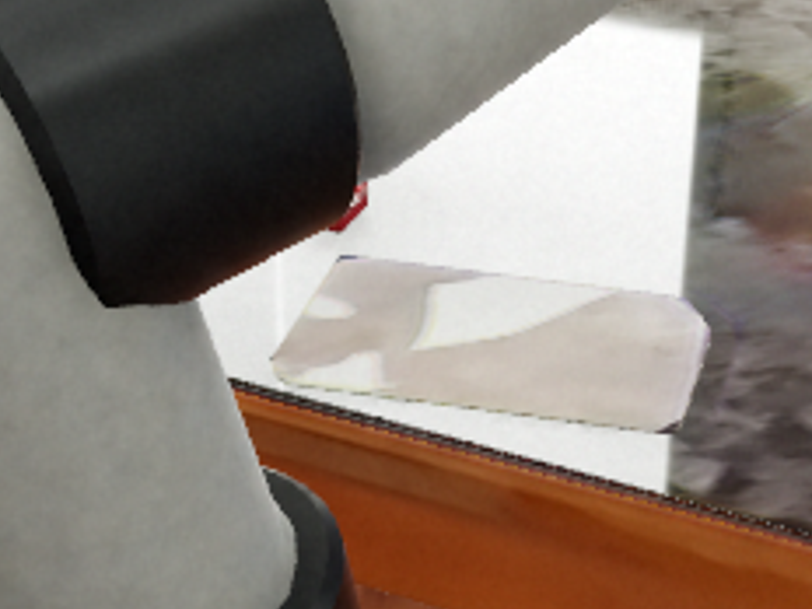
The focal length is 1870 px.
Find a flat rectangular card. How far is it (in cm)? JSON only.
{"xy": [435, 355], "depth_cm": 68.4}
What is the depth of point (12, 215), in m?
0.31
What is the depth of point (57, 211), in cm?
31.9
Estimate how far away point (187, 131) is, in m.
0.33
